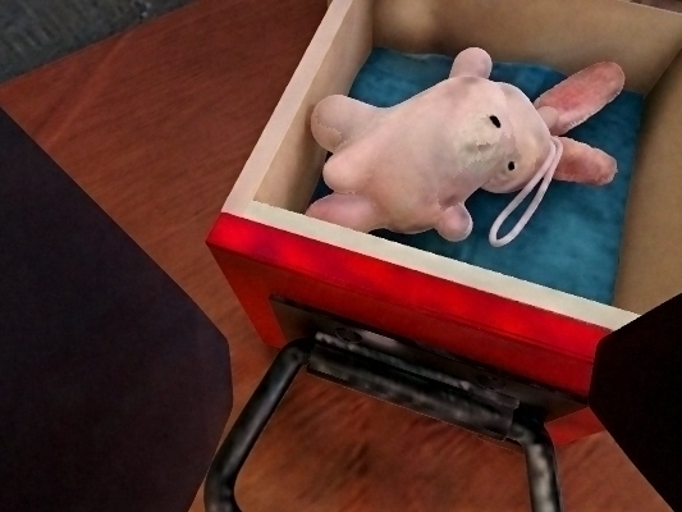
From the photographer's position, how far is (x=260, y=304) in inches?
5.76

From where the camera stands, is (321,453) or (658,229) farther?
(321,453)

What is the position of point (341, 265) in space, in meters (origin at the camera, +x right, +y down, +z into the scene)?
(0.000, 0.002, 0.113)

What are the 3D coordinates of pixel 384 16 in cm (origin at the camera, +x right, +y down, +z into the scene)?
(1.6, -8.9, 18.3)

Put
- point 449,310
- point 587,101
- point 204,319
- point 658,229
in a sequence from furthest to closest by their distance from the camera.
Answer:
point 587,101 > point 658,229 > point 449,310 > point 204,319

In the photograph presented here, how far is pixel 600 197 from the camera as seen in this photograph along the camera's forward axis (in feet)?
0.522

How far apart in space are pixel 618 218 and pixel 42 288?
16.5cm

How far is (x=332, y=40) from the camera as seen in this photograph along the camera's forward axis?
0.479 feet

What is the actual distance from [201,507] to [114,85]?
0.204 metres

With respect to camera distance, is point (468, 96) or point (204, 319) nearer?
point (204, 319)

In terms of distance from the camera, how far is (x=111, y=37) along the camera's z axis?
0.885 ft

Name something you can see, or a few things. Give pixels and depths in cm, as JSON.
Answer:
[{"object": "plush bunny toy", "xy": [370, 163], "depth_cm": 13.4}]

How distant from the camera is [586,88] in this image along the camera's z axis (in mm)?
161

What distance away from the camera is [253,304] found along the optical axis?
149 mm

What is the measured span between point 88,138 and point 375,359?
186 mm

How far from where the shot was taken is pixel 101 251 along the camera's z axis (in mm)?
40

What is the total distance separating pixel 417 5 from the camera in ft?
0.574

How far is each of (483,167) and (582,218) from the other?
0.042 metres
